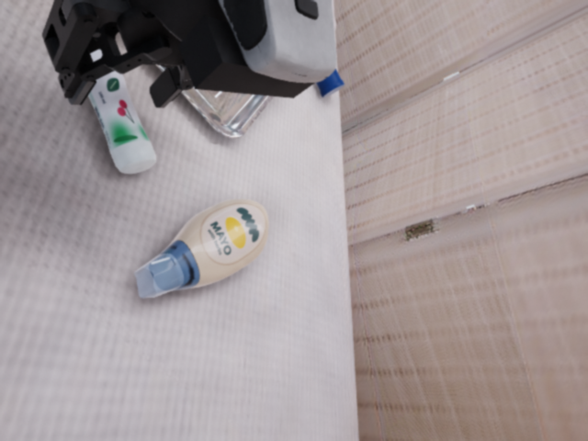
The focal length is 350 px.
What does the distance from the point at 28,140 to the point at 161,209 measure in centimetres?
11.9

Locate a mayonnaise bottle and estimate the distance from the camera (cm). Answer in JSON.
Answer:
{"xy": [197, 256], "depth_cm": 31.2}

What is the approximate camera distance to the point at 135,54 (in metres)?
0.239

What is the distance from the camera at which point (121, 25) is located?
218 millimetres

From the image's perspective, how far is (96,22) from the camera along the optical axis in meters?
0.204

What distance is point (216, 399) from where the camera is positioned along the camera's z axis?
1.092 feet

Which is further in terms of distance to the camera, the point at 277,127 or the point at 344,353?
the point at 277,127

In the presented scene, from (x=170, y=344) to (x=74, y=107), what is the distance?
0.231 meters

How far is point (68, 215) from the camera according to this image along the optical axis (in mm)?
287

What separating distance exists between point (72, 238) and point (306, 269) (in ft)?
0.935

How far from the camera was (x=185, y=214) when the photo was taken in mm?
368

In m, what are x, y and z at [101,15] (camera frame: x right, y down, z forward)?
(-0.116, -0.124, 0.210)

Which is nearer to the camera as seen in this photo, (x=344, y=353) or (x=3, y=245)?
(x=3, y=245)

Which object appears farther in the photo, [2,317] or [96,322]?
[96,322]

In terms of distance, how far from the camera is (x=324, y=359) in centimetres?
45.6

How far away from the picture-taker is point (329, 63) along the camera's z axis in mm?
208

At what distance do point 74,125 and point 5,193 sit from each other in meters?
0.084

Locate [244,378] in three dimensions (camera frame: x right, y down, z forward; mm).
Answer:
(-51, 164, 361)
